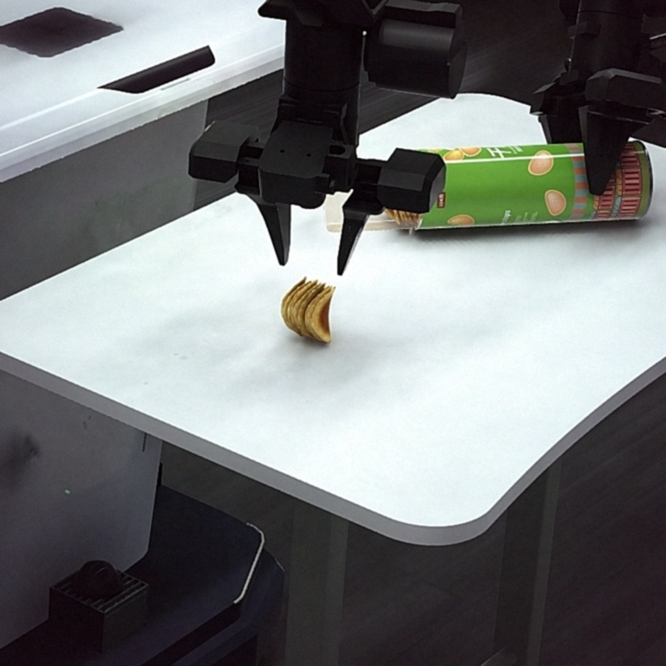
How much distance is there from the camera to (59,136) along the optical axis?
205.8 cm

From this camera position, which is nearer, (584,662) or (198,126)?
(198,126)

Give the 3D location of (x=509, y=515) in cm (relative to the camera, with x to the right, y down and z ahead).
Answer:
(16.4, 17.0, 232.1)

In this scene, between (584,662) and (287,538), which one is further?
(287,538)

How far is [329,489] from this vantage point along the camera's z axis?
1723mm

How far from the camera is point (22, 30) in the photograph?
7.379 ft

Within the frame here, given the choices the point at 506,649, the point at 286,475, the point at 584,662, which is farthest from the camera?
the point at 584,662

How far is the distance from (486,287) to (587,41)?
0.253 m

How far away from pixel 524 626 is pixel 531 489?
147 mm

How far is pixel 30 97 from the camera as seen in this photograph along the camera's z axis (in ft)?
6.907

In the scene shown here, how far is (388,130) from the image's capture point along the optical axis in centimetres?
231.8

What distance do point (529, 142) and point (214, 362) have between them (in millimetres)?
547

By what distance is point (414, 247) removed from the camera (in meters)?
2.089

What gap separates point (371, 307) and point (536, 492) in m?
0.384

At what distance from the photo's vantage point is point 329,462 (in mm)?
1756

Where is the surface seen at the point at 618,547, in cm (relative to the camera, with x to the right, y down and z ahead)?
(33.8, 25.4, 295.3)

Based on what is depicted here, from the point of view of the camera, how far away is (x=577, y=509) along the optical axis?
302.7 centimetres
